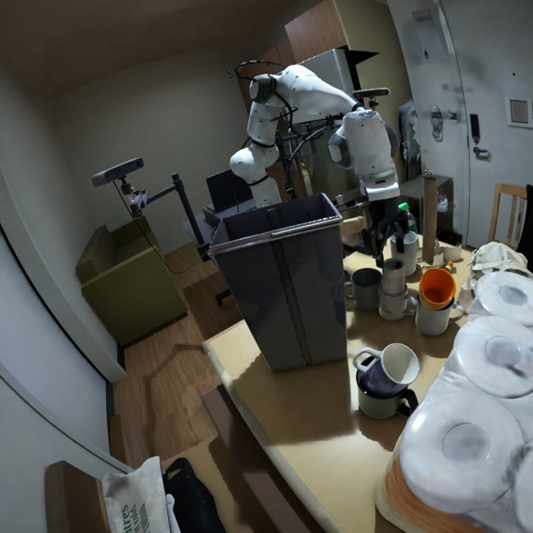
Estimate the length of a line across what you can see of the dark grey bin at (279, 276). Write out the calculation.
Real span ≈ 20.2 cm
Opposite edges: (233, 298), (344, 272)
Span in pixels = √((344 - 233)² + (298 - 272)²) = 114 px
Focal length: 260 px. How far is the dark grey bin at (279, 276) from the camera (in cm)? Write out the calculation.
Distance from the camera = focal length · real span / span in pixels = 260 · 20.2 / 114 = 46.1 cm
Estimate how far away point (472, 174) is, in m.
1.590
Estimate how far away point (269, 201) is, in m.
1.076
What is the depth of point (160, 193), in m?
1.101
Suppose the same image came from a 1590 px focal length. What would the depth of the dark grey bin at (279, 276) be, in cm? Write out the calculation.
Distance from the camera = focal length · real span / span in pixels = 1590 · 20.2 / 114 = 281.7 cm
